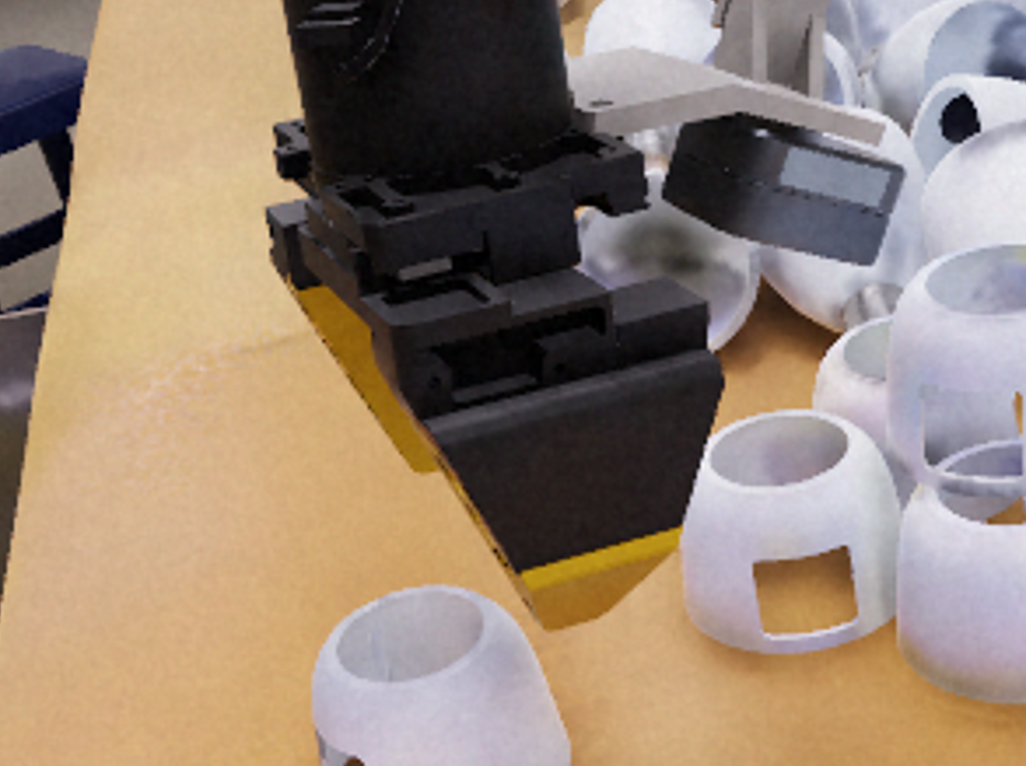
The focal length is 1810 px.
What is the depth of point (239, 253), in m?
0.851
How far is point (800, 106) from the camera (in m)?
0.382
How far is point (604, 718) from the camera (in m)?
0.496
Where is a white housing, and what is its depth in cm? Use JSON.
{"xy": [460, 739], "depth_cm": 44.9}
